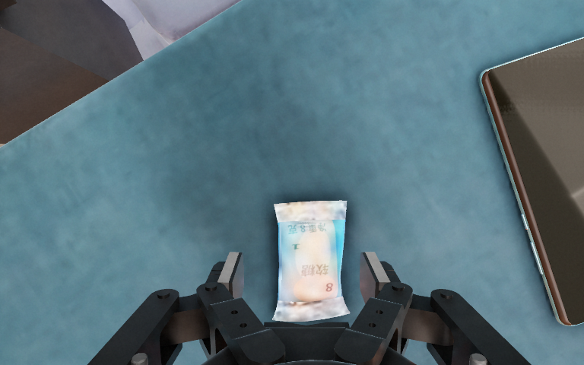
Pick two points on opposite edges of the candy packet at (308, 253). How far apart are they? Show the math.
Actual size: about 7.3 cm
Endpoints: (307, 201), (311, 320)
Size in the image = sqrt((311 - 307)^2 + (320 - 201)^2) = 119 px
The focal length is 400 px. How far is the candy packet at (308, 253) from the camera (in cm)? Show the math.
Depth = focal length * actual size / size in the image = 400 * 7.3 / 119 = 24.5 cm
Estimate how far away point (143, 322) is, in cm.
14.6
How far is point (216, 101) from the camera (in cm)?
25.0
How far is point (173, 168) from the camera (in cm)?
25.1
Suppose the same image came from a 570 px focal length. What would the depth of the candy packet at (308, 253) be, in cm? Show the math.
Depth = focal length * actual size / size in the image = 570 * 7.3 / 119 = 35.0 cm
